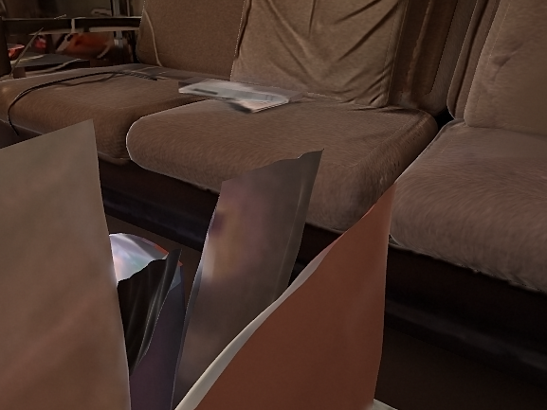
how far away is the surface at <162, 385> from the camera in this shot
[centimeters]
=> 28.8
What depth would a depth sensor at the camera report for the surface at <119, 335>, in centimeters?
=> 19.8
Farther one, the surface at <40, 202> or the surface at <162, 297>?
=> surface at <162, 297>
The surface at <122, 376> and the surface at <252, 25>: which is further from the camera?
=> surface at <252, 25>
Quick one: depth of the black wrinkled sheet at <151, 282>, in centimeters?
=> 22.4
How far is the surface at <252, 25> located from the black wrinkled sheet at <151, 282>, in centimeters?
=> 120.5
